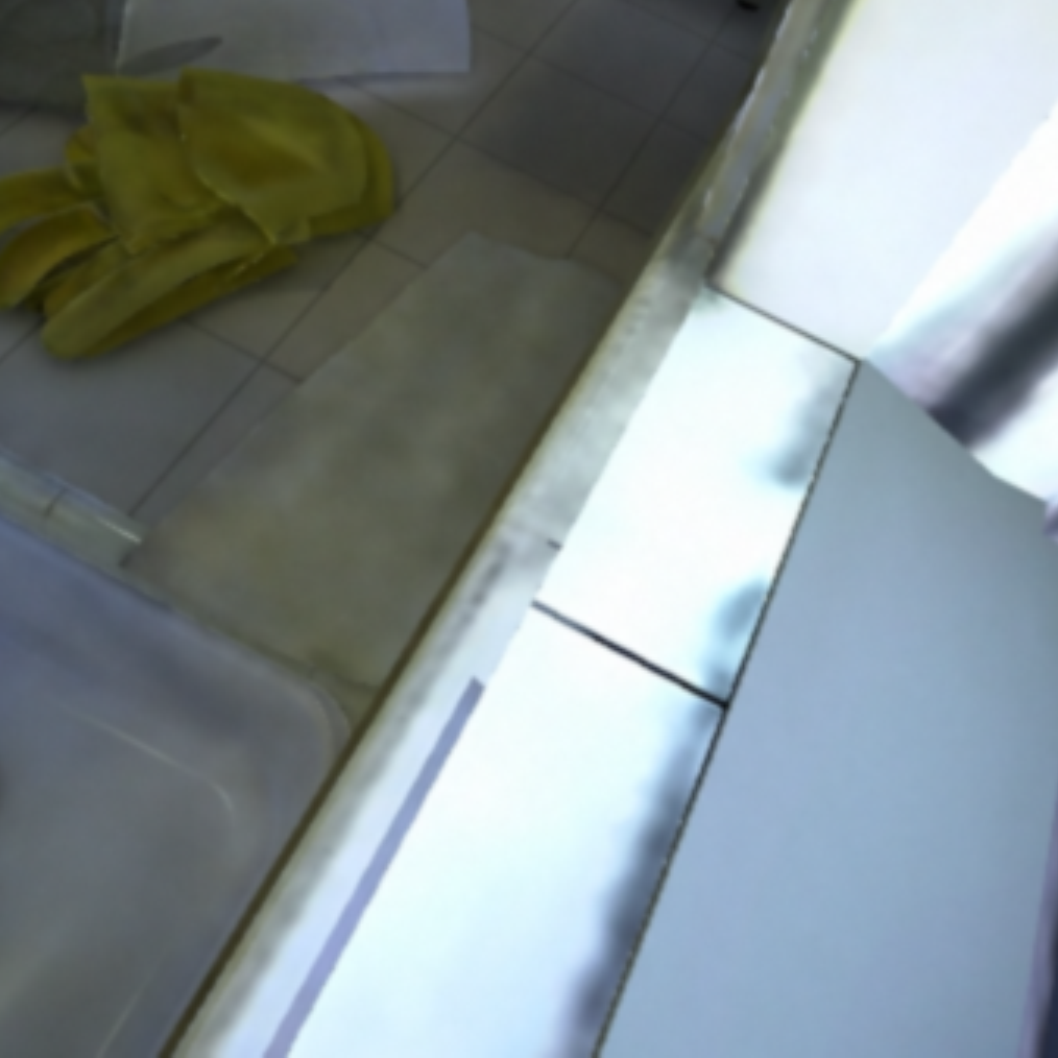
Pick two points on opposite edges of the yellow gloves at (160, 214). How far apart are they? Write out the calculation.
True span ~ 14.7 cm
Edge pixels: (95, 75), (203, 306)
Apparent span = sqrt((203 - 95)**2 + (306 - 75)**2) = 255 px
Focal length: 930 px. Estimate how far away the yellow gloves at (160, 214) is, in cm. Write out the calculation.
Distance from the camera = focal length * true span / apparent span = 930 * 14.7 / 255 = 53.6 cm
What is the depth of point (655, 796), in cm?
17.6
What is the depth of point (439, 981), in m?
0.154
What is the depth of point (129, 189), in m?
0.499
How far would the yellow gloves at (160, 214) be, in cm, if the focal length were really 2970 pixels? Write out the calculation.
Distance from the camera = focal length * true span / apparent span = 2970 * 14.7 / 255 = 171.2 cm
